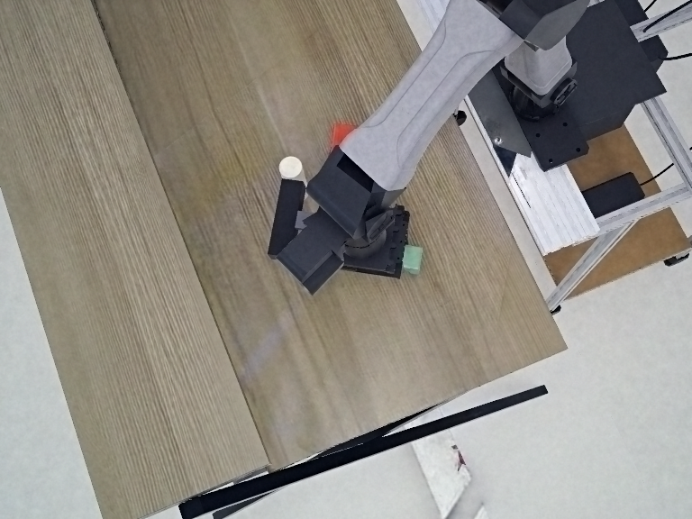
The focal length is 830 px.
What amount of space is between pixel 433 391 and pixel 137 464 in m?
0.366

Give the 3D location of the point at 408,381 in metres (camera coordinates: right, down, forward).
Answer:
(0.078, 0.153, 1.035)

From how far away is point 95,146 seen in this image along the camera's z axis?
0.994 m

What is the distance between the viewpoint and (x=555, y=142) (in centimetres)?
110.8

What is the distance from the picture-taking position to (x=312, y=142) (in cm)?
112.8

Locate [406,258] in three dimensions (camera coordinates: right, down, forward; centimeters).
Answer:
(7.5, -0.2, 102.6)

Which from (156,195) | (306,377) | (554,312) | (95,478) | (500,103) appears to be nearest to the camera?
(95,478)

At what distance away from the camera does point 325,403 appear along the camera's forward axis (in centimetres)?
103.3

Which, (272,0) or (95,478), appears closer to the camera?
(95,478)

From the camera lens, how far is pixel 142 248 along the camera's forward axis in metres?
0.957

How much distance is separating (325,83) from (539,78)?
328mm

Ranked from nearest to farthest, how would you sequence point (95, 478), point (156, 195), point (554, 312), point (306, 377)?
point (95, 478), point (156, 195), point (306, 377), point (554, 312)

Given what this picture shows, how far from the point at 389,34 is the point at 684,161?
1.433 ft

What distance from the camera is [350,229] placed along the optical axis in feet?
2.574

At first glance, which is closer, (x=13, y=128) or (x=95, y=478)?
(x=95, y=478)

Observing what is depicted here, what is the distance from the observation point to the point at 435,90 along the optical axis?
72.9 cm

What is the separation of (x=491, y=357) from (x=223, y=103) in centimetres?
50.3

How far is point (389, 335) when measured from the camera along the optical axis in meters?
1.052

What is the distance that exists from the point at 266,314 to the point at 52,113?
0.362m

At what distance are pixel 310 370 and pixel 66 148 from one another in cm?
40.4

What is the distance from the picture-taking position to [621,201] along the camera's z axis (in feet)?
5.306

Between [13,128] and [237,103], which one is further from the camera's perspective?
[237,103]

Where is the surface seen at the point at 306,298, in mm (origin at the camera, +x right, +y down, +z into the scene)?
(-51, 51, 1070)
